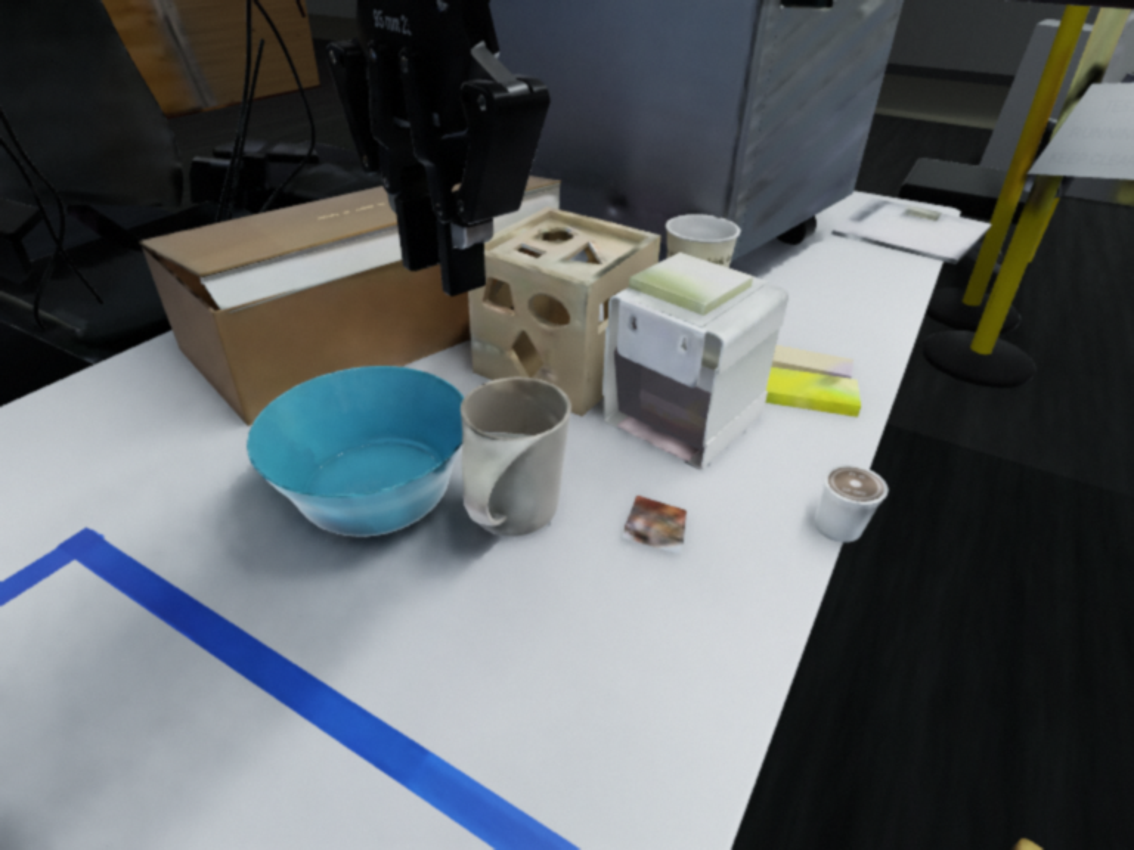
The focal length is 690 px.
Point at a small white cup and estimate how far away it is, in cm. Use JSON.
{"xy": [858, 493], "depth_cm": 53.4}
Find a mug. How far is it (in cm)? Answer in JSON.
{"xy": [511, 453], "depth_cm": 48.1}
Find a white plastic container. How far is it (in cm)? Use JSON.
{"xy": [654, 402], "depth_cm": 63.9}
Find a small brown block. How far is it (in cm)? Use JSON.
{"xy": [662, 533], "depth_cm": 53.9}
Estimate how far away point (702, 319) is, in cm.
55.9
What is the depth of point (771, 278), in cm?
96.6
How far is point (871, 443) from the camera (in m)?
0.66
